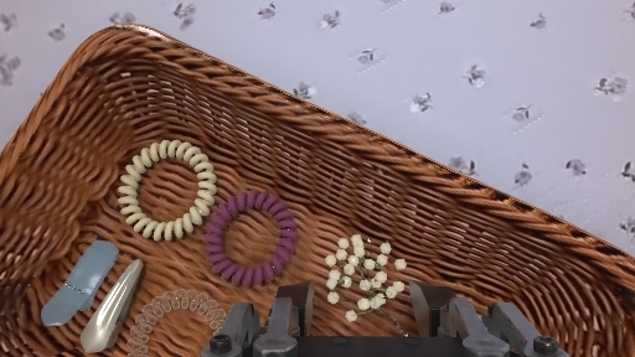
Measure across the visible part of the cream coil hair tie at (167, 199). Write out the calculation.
Physical span ≈ 5.6 cm
Endpoints: (167, 140), (167, 240)
Span in the image = 240 - 140 = 100 px
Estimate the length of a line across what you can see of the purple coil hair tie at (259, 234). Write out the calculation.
Physical span ≈ 4.8 cm
Endpoints: (207, 252), (296, 223)
Span in the image = sqrt((296 - 207)^2 + (252 - 223)^2) = 94 px
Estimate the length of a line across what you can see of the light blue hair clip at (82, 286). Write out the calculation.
Physical span ≈ 1.6 cm
Endpoints: (68, 276), (94, 296)
Span in the image = sqrt((94 - 68)^2 + (296 - 276)^2) = 33 px
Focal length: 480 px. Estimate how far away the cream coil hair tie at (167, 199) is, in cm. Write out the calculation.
Distance = focal length * physical span / span in the image = 480 * 5.6 / 100 = 26.9 cm
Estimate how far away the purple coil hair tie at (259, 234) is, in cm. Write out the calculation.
Distance = focal length * physical span / span in the image = 480 * 4.8 / 94 = 24.5 cm
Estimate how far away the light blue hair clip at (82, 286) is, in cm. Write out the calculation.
Distance = focal length * physical span / span in the image = 480 * 1.6 / 33 = 23.3 cm
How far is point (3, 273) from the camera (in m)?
0.234
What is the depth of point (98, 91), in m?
0.247
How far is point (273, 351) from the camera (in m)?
0.116
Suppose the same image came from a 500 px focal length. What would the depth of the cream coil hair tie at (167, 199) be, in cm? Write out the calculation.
Distance = focal length * physical span / span in the image = 500 * 5.6 / 100 = 28.0 cm
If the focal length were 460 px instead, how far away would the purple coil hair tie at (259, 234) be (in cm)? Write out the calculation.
Distance = focal length * physical span / span in the image = 460 * 4.8 / 94 = 23.5 cm
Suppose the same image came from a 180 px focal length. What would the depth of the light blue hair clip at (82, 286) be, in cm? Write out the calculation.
Distance = focal length * physical span / span in the image = 180 * 1.6 / 33 = 8.7 cm
